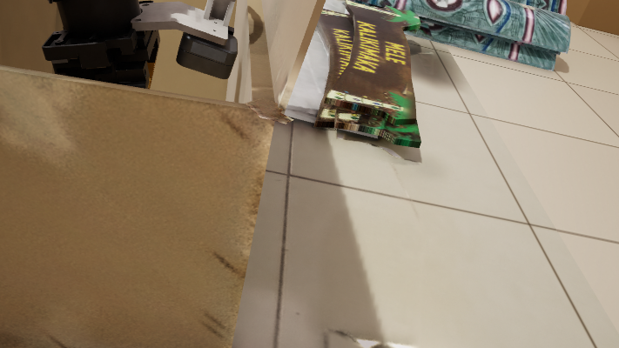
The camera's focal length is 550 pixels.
| excess range of the point at (x=563, y=50) relative to the dark brown lettered sign at (x=380, y=79) (centimeters) | 40.6 |
| distance from camera to the point at (x=185, y=118) (centimeters) | 28.3 |
| the teal patterned curved panel at (x=447, y=37) z-depth (centimeters) | 122.7 |
| the point at (x=70, y=12) distance from lens (centimeters) | 38.6 |
| Euclidean the dark brown lettered sign at (x=380, y=79)–the teal patterned curved panel at (x=447, y=37) (centimeters) | 47.5 |
